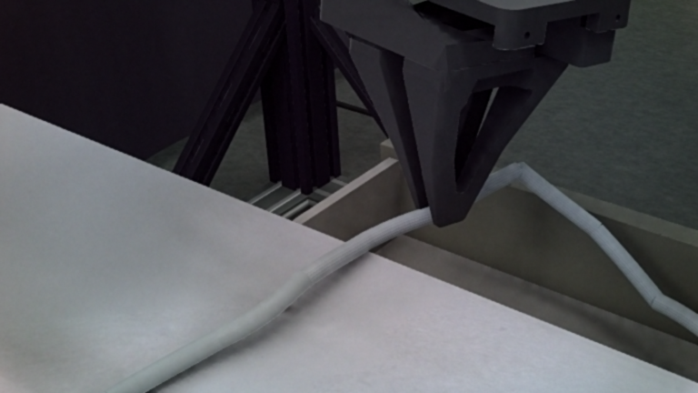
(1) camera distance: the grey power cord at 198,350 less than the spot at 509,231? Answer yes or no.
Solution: Yes.
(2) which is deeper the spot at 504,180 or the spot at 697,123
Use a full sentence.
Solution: Of the spot at 504,180 and the spot at 697,123, the more remote from the camera is the spot at 697,123.
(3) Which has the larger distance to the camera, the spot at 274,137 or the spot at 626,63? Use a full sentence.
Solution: Between the spot at 274,137 and the spot at 626,63, the more distant from the lens is the spot at 626,63.
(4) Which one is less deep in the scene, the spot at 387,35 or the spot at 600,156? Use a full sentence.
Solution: Depth-wise, of the spot at 387,35 and the spot at 600,156, the nearer is the spot at 387,35.
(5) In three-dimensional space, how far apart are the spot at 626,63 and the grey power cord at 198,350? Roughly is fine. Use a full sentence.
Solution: The 3D distance between the spot at 626,63 and the grey power cord at 198,350 comes to 186 centimetres.
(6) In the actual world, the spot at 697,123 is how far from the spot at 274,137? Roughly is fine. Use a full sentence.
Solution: Measured point to point, the spot at 697,123 and the spot at 274,137 are 72 centimetres apart.
